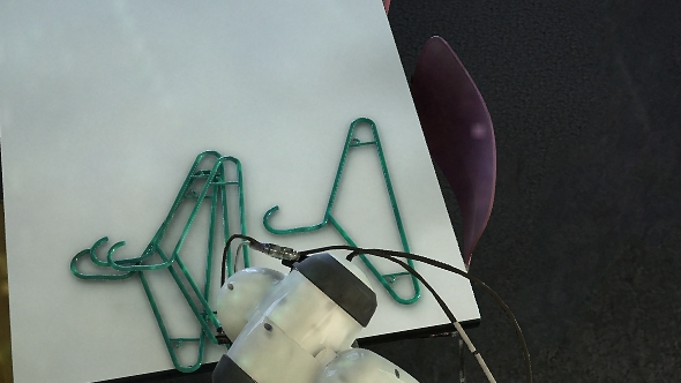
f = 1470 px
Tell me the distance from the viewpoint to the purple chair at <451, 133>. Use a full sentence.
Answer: The z-distance from the camera to the purple chair at <451, 133> is 9.2 feet.
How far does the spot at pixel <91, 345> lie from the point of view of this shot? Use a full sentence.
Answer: The spot at pixel <91, 345> is at a depth of 7.7 feet.
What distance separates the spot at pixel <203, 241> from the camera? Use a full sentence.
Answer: In camera coordinates, the spot at pixel <203, 241> has a depth of 8.2 feet.
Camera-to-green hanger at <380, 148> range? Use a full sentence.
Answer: The green hanger at <380, 148> is at a depth of 8.6 feet.
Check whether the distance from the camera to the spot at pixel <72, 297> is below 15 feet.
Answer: Yes
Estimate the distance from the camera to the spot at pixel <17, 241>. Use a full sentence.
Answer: From the viewpoint of this photo, the spot at pixel <17, 241> is 8.2 feet away.
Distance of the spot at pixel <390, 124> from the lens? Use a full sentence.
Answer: The spot at pixel <390, 124> is at a depth of 8.7 feet.
